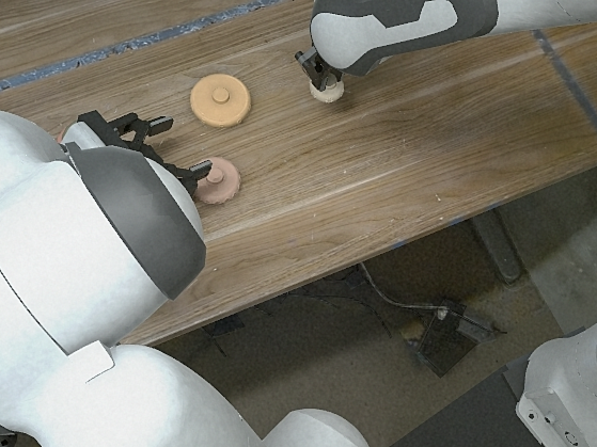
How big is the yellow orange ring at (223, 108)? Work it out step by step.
True size ≈ 9.3 cm
Edges: (190, 100), (250, 100)
Size in the image = 250 - 190 = 60 px
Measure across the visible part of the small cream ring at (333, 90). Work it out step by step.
True size ≈ 5.0 cm
Edges: (311, 94), (342, 82)
Size in the image = √((342 - 311)² + (94 - 82)²) = 33 px
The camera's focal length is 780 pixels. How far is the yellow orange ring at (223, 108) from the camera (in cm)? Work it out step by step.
Distance from the camera = focal length · true size / size in the image = 780 · 9.3 / 60 = 120.9 cm
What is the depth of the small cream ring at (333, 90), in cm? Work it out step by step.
Distance from the camera = focal length · true size / size in the image = 780 · 5.0 / 33 = 118.2 cm
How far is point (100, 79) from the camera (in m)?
1.210
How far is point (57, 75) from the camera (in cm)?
120.4
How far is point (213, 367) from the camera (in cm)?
194.1
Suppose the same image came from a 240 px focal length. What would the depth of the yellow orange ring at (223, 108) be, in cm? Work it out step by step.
Distance from the camera = focal length · true size / size in the image = 240 · 9.3 / 60 = 37.2 cm
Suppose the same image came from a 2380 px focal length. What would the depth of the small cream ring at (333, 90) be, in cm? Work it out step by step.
Distance from the camera = focal length · true size / size in the image = 2380 · 5.0 / 33 = 360.6 cm
